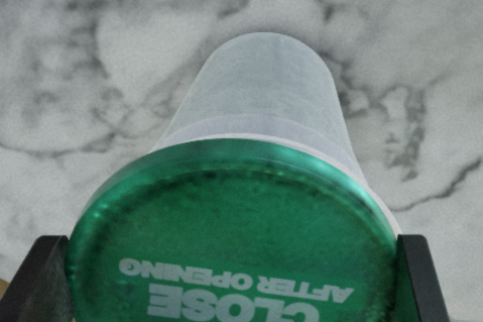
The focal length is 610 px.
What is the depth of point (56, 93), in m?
0.282
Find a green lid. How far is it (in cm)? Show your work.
Pixel: (173, 292)
Opposite edges: (63, 260), (399, 260)
Apparent span = 399 - 63 = 336 px
Physical span ≈ 8.1 cm
Depth = focal length * physical span / apparent span = 610 * 8.1 / 336 = 14.7 cm
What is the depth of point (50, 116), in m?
0.289
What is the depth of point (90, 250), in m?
0.147
